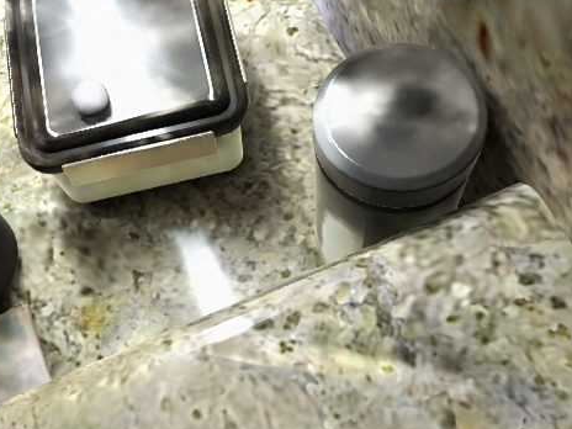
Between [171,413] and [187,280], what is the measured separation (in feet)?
0.486

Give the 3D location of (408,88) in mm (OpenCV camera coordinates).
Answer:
(47, -49, 308)

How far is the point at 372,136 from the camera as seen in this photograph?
30.0 centimetres

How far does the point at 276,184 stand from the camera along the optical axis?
1.439 ft

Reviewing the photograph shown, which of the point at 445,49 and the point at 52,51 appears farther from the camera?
the point at 52,51

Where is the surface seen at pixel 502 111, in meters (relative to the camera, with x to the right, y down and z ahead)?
(0.082, -0.039, 0.304)

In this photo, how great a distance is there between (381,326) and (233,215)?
16.6 cm

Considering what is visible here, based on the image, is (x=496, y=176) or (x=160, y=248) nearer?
(x=496, y=176)

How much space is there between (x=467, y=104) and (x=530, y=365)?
0.326 ft

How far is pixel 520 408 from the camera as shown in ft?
0.890

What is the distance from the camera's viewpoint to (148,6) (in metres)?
0.405

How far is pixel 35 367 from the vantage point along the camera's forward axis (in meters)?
0.388

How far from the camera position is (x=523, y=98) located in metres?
0.284

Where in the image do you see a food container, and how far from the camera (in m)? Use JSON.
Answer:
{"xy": [100, 54], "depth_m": 0.394}

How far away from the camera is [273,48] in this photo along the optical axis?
1.559 ft

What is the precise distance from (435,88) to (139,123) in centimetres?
14.6

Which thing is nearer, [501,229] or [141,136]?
[501,229]

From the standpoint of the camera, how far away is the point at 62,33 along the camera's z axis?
0.400 m
